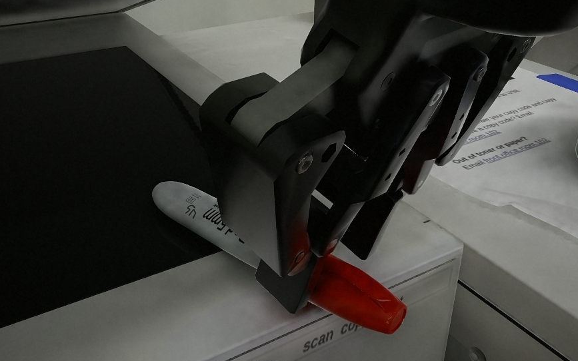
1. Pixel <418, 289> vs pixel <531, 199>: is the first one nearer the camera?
Yes.
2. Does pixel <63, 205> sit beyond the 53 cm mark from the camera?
No.
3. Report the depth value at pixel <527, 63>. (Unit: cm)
54.5 cm.
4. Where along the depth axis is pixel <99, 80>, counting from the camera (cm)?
44.1 cm.
